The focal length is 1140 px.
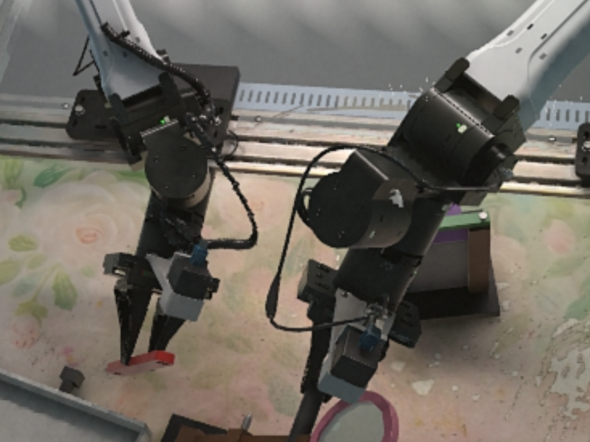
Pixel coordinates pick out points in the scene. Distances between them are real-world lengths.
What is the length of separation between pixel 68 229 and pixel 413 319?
1.833 feet

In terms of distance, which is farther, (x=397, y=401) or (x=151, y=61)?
(x=397, y=401)

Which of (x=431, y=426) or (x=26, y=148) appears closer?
(x=431, y=426)

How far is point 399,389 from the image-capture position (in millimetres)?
1196

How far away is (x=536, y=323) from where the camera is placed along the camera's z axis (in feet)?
3.985

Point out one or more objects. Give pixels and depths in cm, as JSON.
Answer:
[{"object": "red stay", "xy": [131, 368], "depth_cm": 109.0}]

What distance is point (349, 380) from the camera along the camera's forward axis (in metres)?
0.847

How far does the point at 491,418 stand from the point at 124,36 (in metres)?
0.529

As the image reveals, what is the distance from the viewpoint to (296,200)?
0.863 m

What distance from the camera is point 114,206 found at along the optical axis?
53.68 inches

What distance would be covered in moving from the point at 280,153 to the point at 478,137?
21.56 inches

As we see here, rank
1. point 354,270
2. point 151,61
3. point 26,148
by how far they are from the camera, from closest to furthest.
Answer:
point 354,270
point 151,61
point 26,148

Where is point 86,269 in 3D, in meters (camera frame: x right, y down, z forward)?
(-0.243, 0.056, 1.323)

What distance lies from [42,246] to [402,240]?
0.594 meters

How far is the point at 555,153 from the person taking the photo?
132.6cm

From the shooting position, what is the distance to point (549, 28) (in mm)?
865

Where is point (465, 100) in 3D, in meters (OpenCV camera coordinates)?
(0.130, -0.092, 0.874)

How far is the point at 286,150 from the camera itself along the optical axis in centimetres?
137.9
